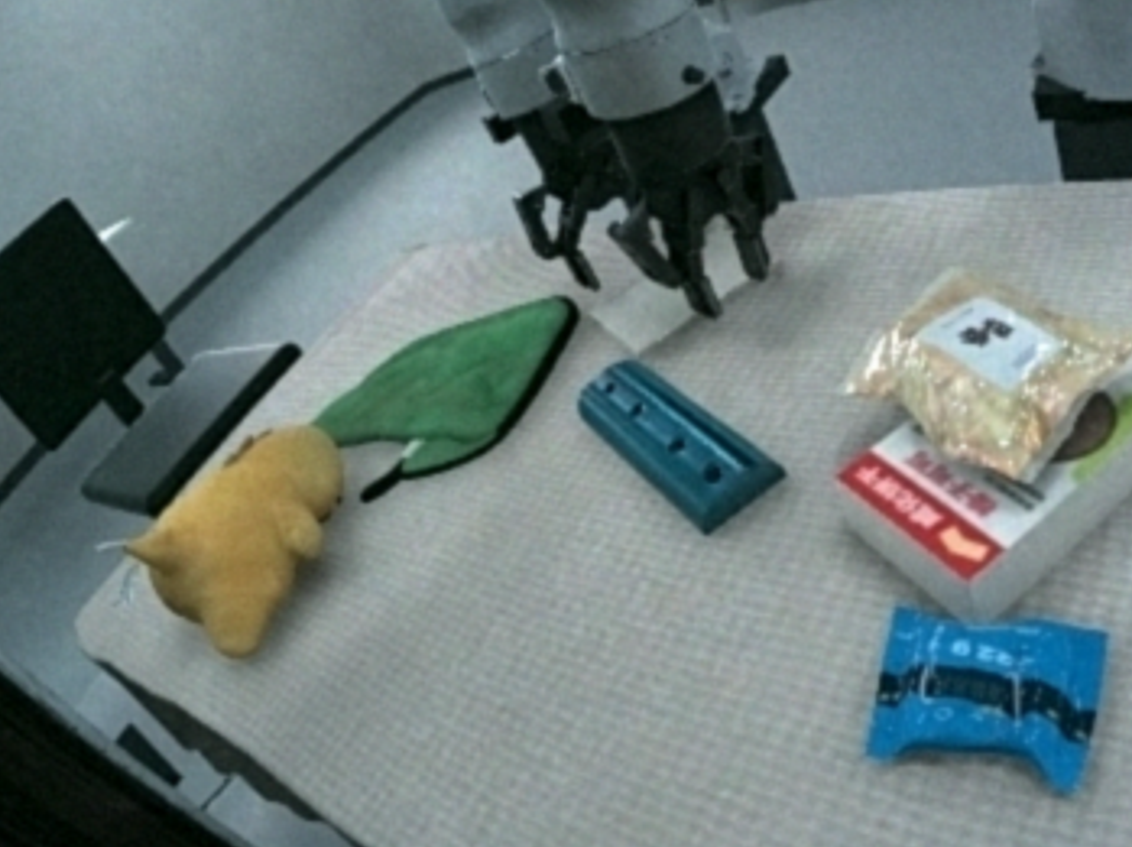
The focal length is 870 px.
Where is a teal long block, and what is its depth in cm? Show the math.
Position in the image: (643, 400)
Endpoints: (642, 477), (707, 409)
Span in pixels = sqrt((707 - 642)^2 + (477 - 409)^2) = 94 px
Actual span: about 5.8 cm
Depth = focal length * actual span / span in pixels = 870 * 5.8 / 94 = 53.7 cm
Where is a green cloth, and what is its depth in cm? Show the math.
Position in the image: (455, 397)
Endpoints: (383, 441), (580, 310)
Span in pixels = sqrt((580 - 383)^2 + (441 - 310)^2) = 237 px
Actual span: about 19.7 cm
Depth = focal length * actual span / span in pixels = 870 * 19.7 / 237 = 72.3 cm
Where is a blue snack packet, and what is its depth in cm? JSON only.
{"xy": [984, 686], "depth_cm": 32.1}
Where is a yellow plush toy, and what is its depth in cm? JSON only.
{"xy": [199, 559], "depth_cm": 57.1}
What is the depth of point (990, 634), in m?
0.337
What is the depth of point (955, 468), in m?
0.381
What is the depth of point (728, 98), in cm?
89.2
